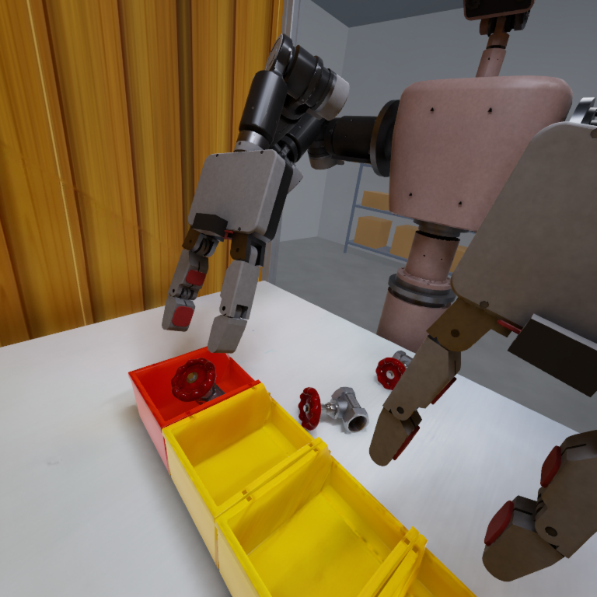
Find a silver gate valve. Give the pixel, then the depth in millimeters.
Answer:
(359, 417), 492 millimeters

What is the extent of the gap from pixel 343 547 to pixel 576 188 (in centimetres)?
37.7

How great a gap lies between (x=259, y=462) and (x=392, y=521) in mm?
173

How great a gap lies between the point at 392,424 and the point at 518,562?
11.0 cm

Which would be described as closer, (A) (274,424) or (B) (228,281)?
(B) (228,281)

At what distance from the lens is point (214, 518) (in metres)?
0.266

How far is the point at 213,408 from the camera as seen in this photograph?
37.7cm

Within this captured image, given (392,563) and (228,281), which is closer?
(392,563)

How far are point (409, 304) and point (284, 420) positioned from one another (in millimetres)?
440

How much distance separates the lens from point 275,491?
0.303 m

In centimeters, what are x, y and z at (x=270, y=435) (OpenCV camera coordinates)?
(-4.1, 19.9, 44.6)

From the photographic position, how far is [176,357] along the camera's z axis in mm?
458

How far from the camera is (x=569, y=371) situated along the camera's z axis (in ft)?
0.520

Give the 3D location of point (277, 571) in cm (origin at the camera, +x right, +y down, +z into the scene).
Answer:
(-2.0, 26.8, 30.1)

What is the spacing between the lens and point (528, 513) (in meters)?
0.212

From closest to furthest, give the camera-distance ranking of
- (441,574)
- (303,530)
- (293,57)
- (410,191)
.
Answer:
(441,574), (303,530), (293,57), (410,191)

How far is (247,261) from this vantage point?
0.400 m

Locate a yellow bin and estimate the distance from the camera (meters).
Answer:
(256, 446), 0.426 meters

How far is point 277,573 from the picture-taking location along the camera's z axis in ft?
0.983
